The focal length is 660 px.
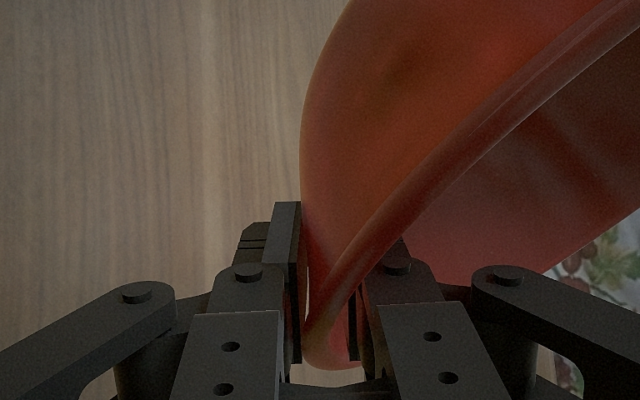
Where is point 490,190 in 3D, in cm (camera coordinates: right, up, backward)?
(5.6, 0.3, -21.6)

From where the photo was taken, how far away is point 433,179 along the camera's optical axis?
0.283 ft

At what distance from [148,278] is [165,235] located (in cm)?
2.3

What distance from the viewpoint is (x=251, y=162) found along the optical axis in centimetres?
36.7

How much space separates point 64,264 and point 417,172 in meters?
0.212

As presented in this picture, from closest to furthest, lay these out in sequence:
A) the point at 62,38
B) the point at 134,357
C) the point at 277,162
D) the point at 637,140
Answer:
1. the point at 134,357
2. the point at 637,140
3. the point at 62,38
4. the point at 277,162

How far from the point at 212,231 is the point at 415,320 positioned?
0.254 m

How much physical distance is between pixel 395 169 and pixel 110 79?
0.765 ft

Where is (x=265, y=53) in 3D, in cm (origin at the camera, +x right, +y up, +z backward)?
(-3.3, 8.8, -39.4)

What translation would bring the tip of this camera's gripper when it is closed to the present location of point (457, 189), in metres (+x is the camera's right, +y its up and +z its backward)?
(0.045, 0.015, -0.060)

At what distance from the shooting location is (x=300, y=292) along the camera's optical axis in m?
0.131

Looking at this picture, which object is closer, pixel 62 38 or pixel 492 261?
pixel 492 261

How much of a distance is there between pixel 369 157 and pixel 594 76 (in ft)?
0.433

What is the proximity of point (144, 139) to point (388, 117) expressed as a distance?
22.6 cm

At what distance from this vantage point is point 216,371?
0.079 metres

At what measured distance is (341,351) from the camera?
6.03 inches

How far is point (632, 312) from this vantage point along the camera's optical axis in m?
0.098

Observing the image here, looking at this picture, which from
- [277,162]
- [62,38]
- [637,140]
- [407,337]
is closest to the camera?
[407,337]

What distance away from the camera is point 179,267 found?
31.2 centimetres

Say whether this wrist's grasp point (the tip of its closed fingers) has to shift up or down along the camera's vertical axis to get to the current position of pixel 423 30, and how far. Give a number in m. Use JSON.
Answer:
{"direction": "up", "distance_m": 0.038}

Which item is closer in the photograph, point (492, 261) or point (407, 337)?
point (407, 337)

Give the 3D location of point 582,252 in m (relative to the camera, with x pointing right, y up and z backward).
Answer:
(0.293, -0.058, -0.731)

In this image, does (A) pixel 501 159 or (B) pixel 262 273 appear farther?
(A) pixel 501 159

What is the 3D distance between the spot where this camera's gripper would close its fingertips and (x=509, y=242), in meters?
0.088

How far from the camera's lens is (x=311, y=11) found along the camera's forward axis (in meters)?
0.443

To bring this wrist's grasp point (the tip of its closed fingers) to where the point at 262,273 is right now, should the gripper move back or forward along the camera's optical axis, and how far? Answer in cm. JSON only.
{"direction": "back", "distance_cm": 3.8}

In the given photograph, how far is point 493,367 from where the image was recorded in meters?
0.078
